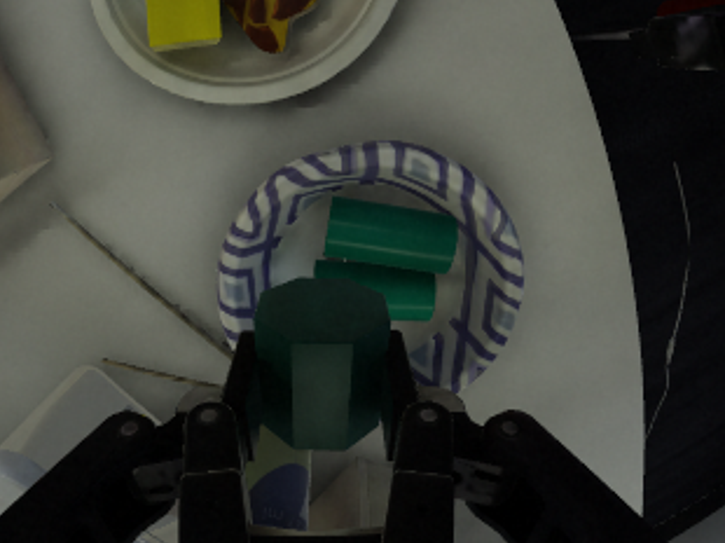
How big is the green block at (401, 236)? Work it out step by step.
True size ~ 5.9 cm
Edges: (327, 225), (455, 245)
Size in pixels = sqrt((455 - 327)**2 + (245 - 225)**2) = 130 px
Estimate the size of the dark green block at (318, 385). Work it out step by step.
True size ~ 5.2 cm
Edges: (315, 449), (324, 279)
Size in pixels = sqrt((324 - 315)**2 + (449 - 279)**2) = 170 px
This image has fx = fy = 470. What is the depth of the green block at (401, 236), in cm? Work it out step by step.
Depth = focal length * true size / size in pixels = 470 * 5.9 / 130 = 21.3 cm
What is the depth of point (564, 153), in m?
0.220
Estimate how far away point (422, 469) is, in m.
0.086
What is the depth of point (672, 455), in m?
1.414
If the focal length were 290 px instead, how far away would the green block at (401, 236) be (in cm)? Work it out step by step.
Depth = focal length * true size / size in pixels = 290 * 5.9 / 130 = 13.2 cm
